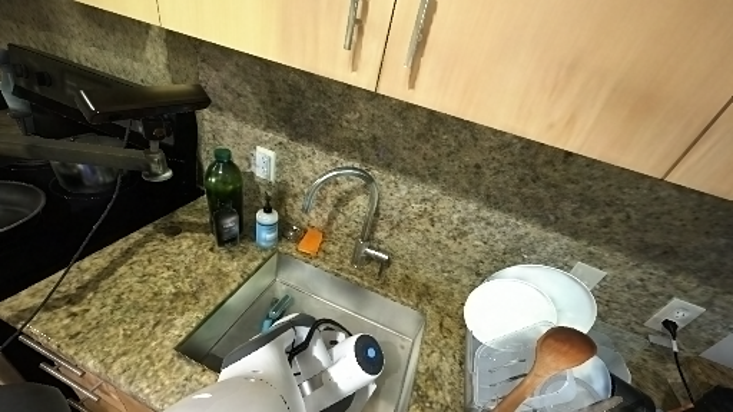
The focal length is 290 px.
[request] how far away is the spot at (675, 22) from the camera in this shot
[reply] 310 mm.
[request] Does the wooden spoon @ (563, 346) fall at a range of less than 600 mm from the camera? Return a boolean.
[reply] True
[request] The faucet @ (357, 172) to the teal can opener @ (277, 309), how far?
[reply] 494 mm.
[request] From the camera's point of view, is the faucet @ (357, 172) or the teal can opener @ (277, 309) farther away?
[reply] The teal can opener.
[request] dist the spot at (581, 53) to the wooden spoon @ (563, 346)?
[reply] 418 mm.
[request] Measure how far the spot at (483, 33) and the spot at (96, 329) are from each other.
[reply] 922 mm.
